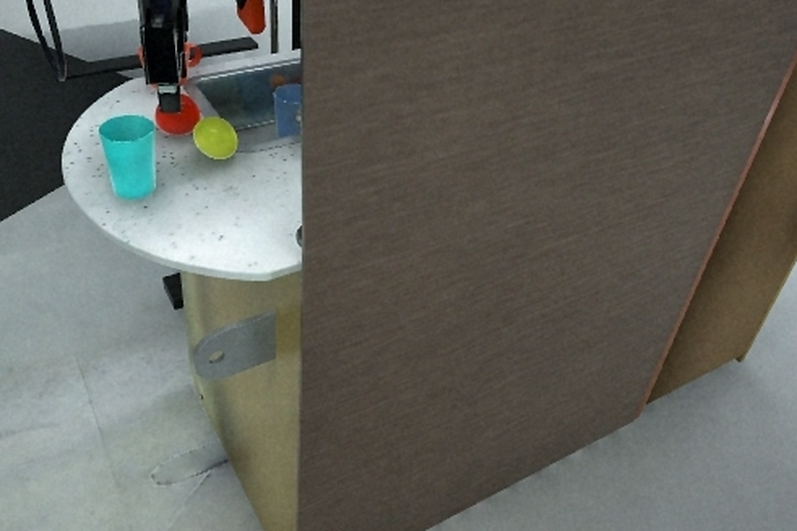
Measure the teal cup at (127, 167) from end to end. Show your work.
Physical size ≈ 7.8 cm
Opposite edges: (126, 115), (128, 199)
Apparent size = √((128 - 126)² + (199 - 115)²) = 84 px
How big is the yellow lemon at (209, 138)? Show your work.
Physical size ≈ 4.4 cm
Opposite edges: (193, 138), (236, 138)
Apparent size = 236 - 193 = 43 px
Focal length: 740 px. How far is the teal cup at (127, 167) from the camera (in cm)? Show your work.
Depth = focal length · physical size / apparent size = 740 · 7.8 / 84 = 68.7 cm
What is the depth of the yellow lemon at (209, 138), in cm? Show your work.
Depth = focal length · physical size / apparent size = 740 · 4.4 / 43 = 75.7 cm
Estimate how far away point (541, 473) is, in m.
1.12
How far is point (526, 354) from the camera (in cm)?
90.5
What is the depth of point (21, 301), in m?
1.36
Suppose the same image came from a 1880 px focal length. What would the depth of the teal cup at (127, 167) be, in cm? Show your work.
Depth = focal length · physical size / apparent size = 1880 · 7.8 / 84 = 174.6 cm
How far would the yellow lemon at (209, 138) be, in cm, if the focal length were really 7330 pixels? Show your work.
Depth = focal length · physical size / apparent size = 7330 · 4.4 / 43 = 750.0 cm
